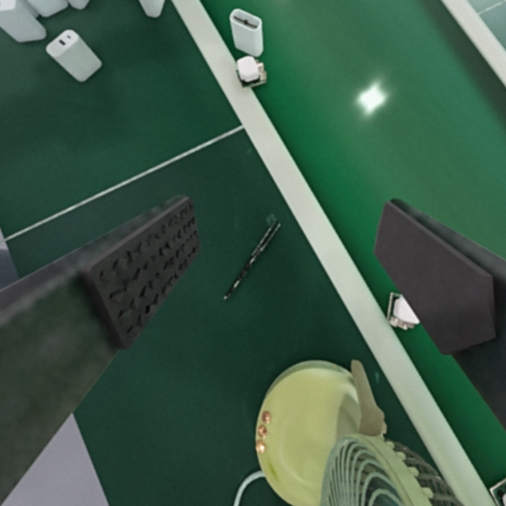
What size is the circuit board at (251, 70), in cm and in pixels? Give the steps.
Actual span ≈ 4.6 cm
Edge pixels: (237, 76), (263, 66)
Apparent span = √((263 - 237)² + (76 - 66)²) = 28 px
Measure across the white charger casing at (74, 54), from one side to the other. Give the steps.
Actual span ≈ 4.7 cm
Edge pixels: (63, 66), (85, 43)
Apparent span = √((85 - 63)² + (66 - 43)²) = 32 px
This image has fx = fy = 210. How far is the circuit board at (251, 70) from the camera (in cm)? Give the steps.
Depth = focal length · actual span / apparent span = 210 · 4.6 / 28 = 34.5 cm
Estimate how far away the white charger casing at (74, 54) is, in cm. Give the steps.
Depth = focal length · actual span / apparent span = 210 · 4.7 / 32 = 30.8 cm
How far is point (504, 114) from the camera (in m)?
0.36
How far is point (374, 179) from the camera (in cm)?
33.7
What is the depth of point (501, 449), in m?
0.29
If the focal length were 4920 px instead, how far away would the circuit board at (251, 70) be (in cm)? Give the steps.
Depth = focal length · actual span / apparent span = 4920 · 4.6 / 28 = 808.3 cm
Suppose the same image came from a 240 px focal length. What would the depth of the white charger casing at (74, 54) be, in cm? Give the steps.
Depth = focal length · actual span / apparent span = 240 · 4.7 / 32 = 35.2 cm
